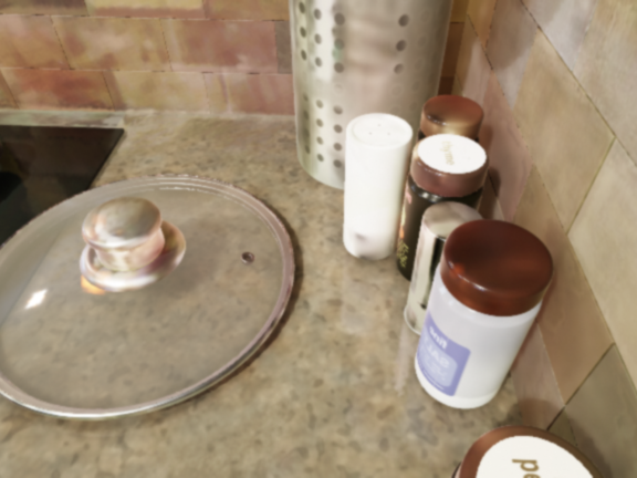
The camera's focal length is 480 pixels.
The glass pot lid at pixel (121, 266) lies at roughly 10.8 inches from the camera.
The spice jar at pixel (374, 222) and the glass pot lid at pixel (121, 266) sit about 5.9 inches from each other.
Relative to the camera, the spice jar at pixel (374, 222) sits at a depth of 11.7 inches.
